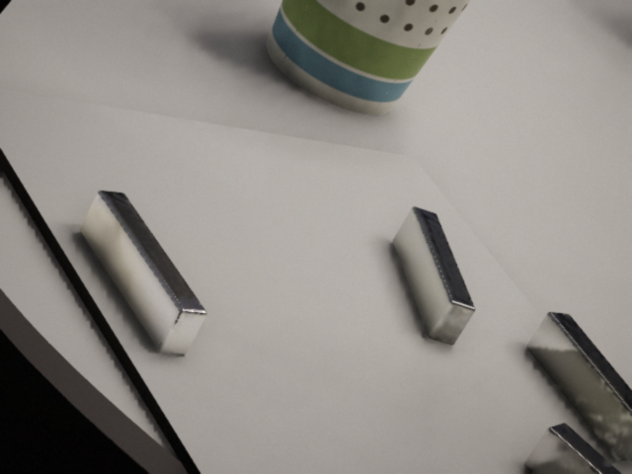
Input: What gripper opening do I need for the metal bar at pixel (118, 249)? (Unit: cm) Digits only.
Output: 1.9
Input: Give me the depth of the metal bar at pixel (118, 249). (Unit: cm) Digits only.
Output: 74.7
